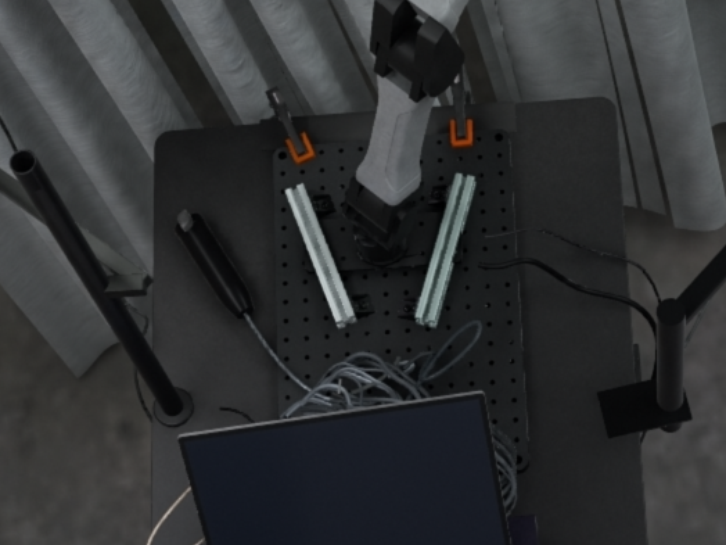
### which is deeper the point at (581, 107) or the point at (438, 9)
Ranking the point at (581, 107) and the point at (438, 9) by depth, the farther comes out as the point at (581, 107).

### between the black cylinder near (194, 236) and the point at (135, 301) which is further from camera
Given the black cylinder near (194, 236) and the point at (135, 301), the farther one from the lens is the point at (135, 301).

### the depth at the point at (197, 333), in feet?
The distance between the lens and the point at (197, 333) is 9.7 feet.

